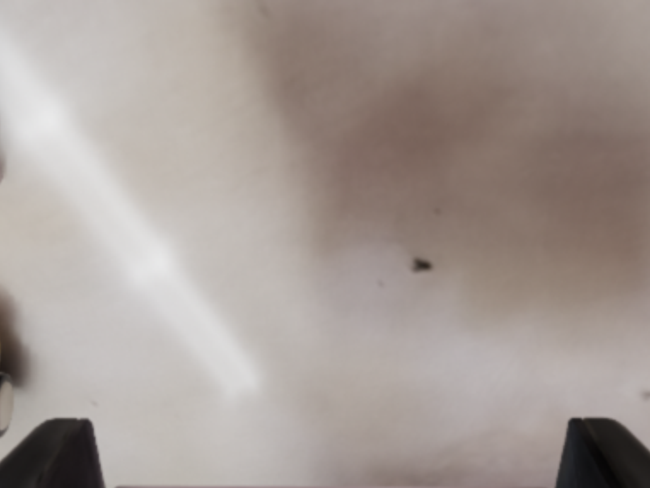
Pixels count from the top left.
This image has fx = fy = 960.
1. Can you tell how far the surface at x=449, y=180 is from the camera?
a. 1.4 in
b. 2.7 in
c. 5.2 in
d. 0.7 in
c
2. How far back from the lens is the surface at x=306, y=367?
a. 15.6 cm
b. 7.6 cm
a
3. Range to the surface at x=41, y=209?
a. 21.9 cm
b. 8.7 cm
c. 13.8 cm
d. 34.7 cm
c
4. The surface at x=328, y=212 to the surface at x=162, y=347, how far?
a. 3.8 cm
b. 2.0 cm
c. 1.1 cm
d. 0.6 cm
a
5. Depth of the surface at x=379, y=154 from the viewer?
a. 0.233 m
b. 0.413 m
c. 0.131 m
c
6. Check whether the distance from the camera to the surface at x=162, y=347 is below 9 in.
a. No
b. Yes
b
